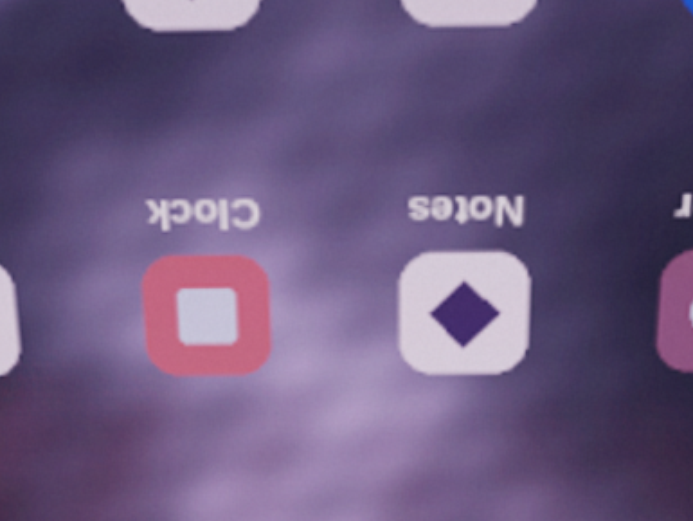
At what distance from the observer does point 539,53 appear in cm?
8.0

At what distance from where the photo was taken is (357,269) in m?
0.084

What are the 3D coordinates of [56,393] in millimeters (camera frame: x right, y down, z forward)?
(-20, 9, 87)

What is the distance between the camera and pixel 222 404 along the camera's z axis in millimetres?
87

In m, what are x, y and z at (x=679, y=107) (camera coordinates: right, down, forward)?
(0.021, -0.010, 0.081)

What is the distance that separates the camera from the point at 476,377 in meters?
0.086

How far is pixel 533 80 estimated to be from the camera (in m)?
0.081

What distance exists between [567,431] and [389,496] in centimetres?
1.3

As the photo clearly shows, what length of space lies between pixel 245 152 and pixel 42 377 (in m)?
0.021

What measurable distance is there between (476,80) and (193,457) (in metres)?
0.032

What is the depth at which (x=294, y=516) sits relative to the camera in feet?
0.294

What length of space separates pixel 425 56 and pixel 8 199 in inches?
1.11

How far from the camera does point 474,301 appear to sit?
0.278 ft

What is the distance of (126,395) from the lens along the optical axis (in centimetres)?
8.7

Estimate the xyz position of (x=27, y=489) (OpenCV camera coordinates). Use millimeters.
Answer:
(-22, 16, 89)

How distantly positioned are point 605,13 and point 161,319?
35 mm

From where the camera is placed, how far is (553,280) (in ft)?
0.277
